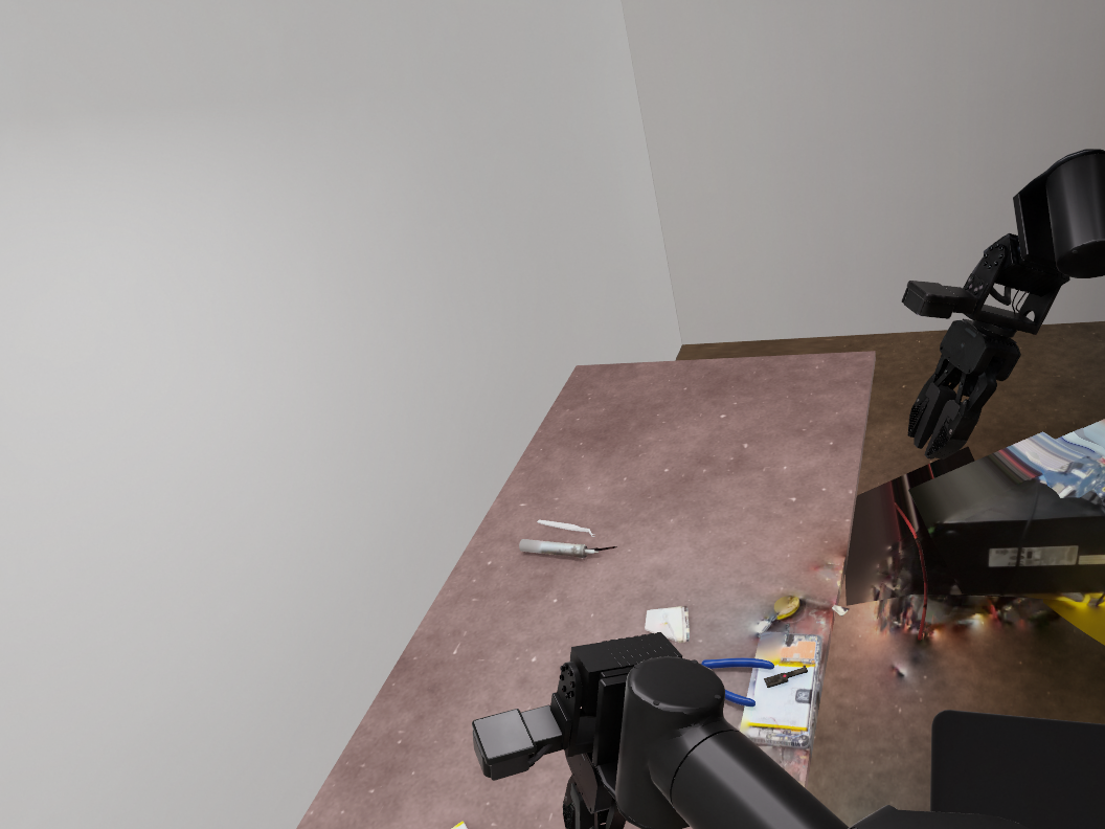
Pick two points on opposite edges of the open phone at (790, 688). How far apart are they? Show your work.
Physical span ≈ 7.6 cm
Edges: (749, 683), (814, 692)
Span in pixels = √((814 − 749)² + (692 − 683)²) = 66 px
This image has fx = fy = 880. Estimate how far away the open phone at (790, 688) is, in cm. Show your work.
Distance = focal length × physical span ÷ span in pixels = 880 × 7.6 ÷ 66 = 101.3 cm
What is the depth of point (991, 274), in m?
1.036
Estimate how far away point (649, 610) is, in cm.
118.8
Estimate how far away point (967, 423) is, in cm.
111.0
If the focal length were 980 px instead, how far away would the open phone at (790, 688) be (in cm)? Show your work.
Distance = focal length × physical span ÷ span in pixels = 980 × 7.6 ÷ 66 = 112.8 cm
